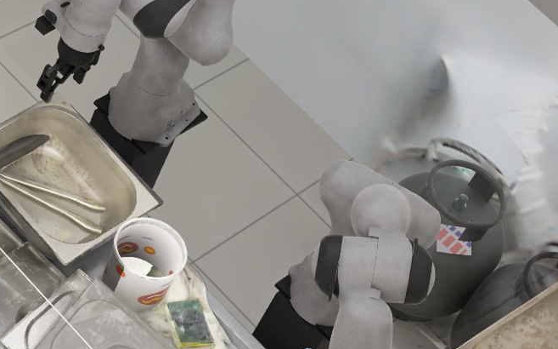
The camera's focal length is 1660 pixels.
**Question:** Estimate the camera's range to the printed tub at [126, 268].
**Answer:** About 3.24 m.

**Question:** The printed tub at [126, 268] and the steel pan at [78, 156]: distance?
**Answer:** About 0.34 m.

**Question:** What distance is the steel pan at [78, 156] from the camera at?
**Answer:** About 3.47 m.

